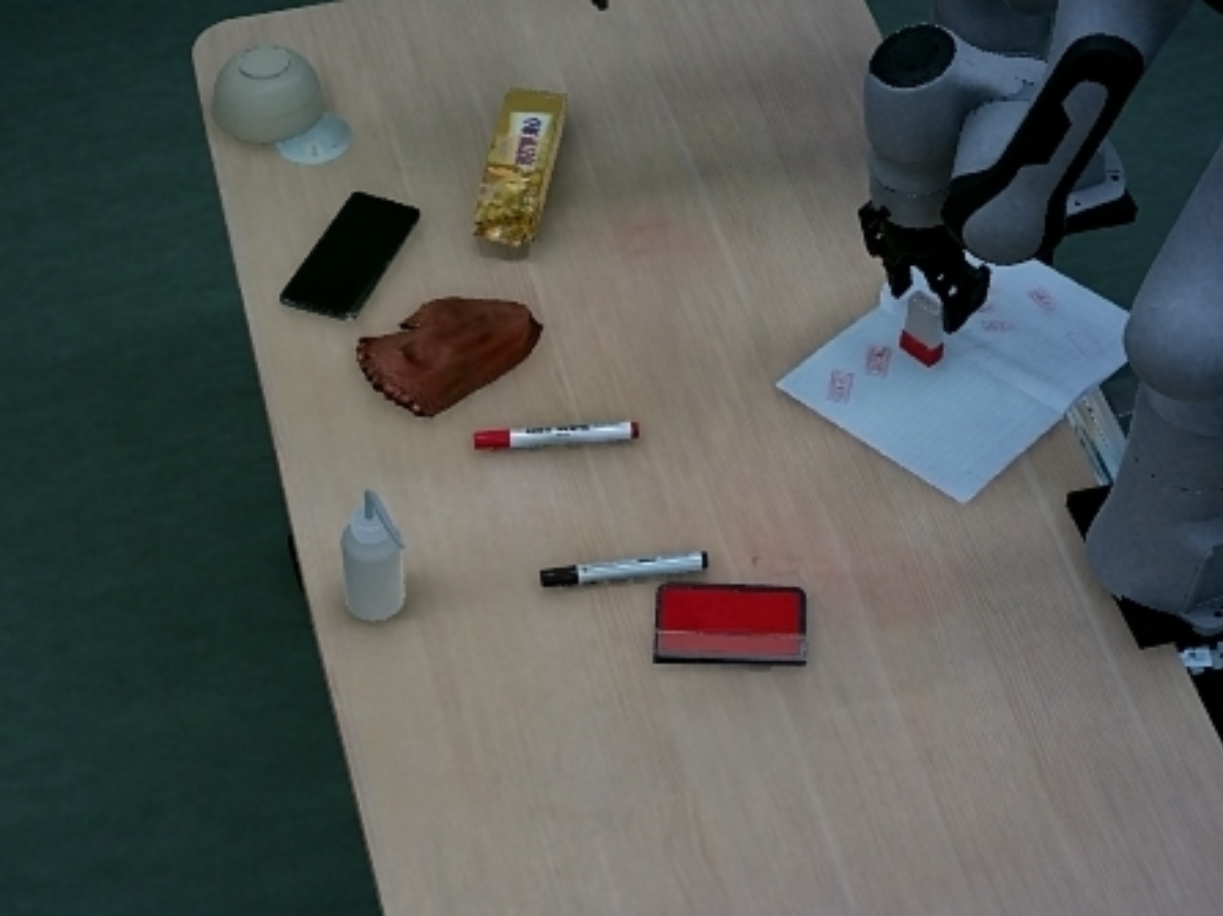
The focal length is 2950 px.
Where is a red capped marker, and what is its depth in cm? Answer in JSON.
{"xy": [626, 431], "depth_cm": 265.2}
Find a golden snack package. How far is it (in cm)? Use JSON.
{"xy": [511, 149], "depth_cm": 285.5}
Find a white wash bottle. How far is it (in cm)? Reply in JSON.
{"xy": [385, 588], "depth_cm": 249.2}
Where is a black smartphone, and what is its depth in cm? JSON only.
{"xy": [316, 289], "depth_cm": 278.2}
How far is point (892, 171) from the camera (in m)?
2.473
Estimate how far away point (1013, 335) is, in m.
2.738
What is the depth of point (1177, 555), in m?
2.463
